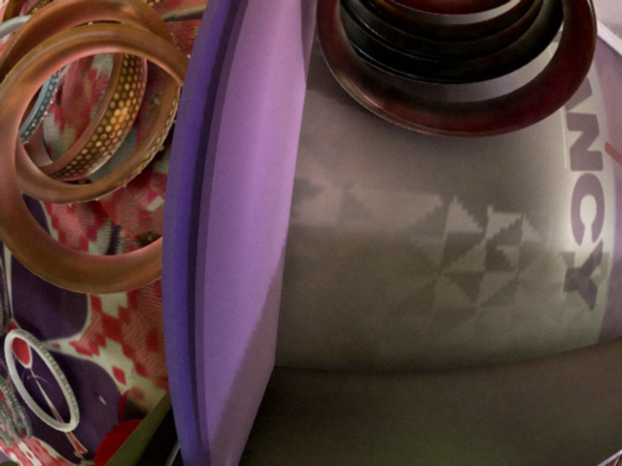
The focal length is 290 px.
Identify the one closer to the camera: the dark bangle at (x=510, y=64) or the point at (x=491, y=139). the dark bangle at (x=510, y=64)
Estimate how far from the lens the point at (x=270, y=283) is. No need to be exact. 6 centimeters
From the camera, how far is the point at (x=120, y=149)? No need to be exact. 9 centimeters
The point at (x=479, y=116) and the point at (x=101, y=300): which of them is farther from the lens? the point at (x=101, y=300)
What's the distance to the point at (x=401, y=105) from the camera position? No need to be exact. 8 centimeters
